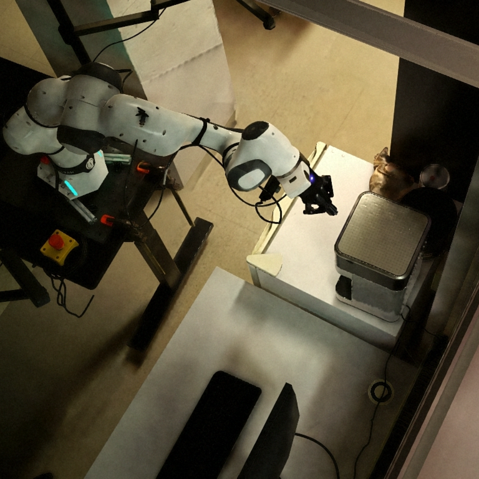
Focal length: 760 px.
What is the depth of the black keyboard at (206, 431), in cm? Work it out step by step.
True size ≈ 16.2 cm
Edge pixels: (187, 421), (233, 447)
Apparent size = √((233 − 187)² + (447 − 421)²) = 53 px
Distance from the camera = focal length × true size ÷ apparent size = 760 × 16.2 ÷ 53 = 232.3 cm
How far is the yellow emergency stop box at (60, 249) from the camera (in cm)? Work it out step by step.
True size ≈ 9.8 cm
Edge pixels: (51, 261), (71, 237)
Apparent size = √((71 − 51)² + (261 − 237)²) = 31 px
Distance from the camera = focal length × true size ÷ apparent size = 760 × 9.8 ÷ 31 = 240.3 cm
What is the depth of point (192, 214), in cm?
332.7
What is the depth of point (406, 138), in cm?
222.5
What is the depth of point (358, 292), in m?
2.099
